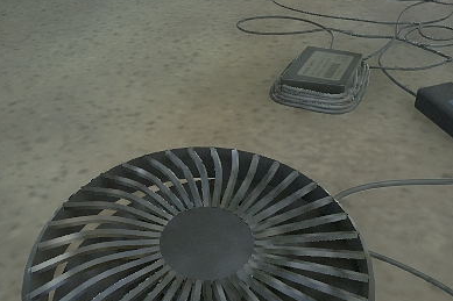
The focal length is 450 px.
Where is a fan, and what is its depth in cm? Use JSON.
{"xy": [241, 258], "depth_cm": 25.9}
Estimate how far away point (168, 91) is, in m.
0.61
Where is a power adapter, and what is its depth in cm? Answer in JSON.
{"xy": [304, 71], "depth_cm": 57.6}
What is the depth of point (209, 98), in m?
0.59
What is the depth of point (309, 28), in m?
0.77
